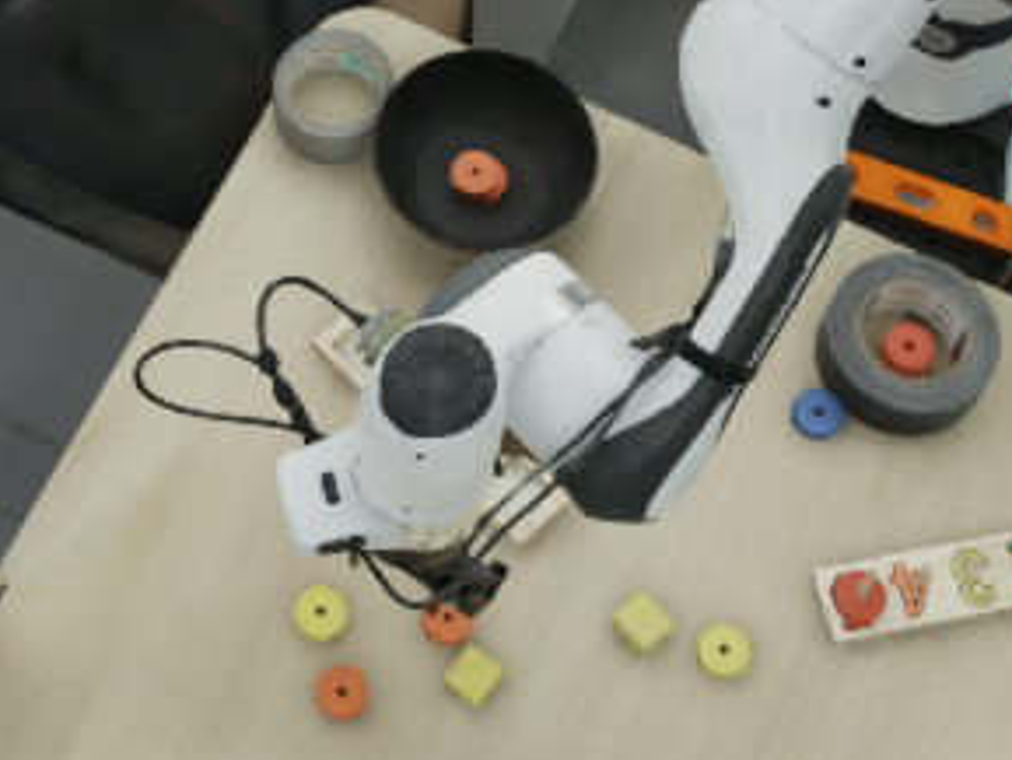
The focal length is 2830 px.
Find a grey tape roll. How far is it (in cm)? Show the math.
Pixel: (842, 323)
Edge pixels: (866, 426), (948, 262)
Apparent span = sqrt((948 - 866)**2 + (426 - 262)**2) = 183 px
True span ~ 13.6 cm
Distance from the camera = focal length * true span / apparent span = 2830 * 13.6 / 183 = 210.3 cm
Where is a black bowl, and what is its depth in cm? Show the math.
Pixel: (425, 145)
Edge pixels: (372, 154), (597, 154)
Apparent span = 597 - 372 = 225 px
True span ~ 17.0 cm
Distance from the camera = focal length * true span / apparent span = 2830 * 17.0 / 225 = 213.8 cm
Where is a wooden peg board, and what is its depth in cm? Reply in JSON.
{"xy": [922, 604], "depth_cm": 200.7}
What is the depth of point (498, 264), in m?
1.725
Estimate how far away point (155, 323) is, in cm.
212.5
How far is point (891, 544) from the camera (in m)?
2.042
